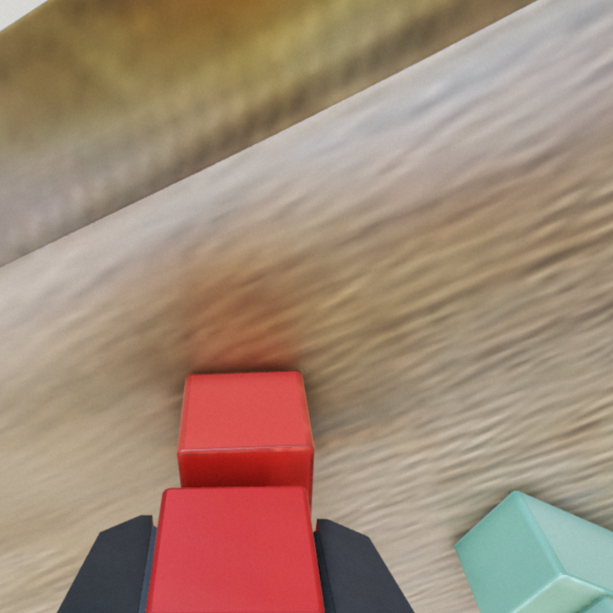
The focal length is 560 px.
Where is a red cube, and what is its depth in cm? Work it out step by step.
Location: (252, 570)
Endpoints: (147, 600), (322, 597)
Apparent size = √((322 − 147)² + (600 − 597)²) = 175 px
Actual size ≈ 2.9 cm
Distance from the camera = focal length × actual size / apparent size = 560 × 2.9 / 175 = 9.3 cm
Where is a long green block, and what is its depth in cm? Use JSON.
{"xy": [525, 568], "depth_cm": 15.0}
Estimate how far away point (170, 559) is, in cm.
10.0
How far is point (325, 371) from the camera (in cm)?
14.2
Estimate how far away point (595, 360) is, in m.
0.140
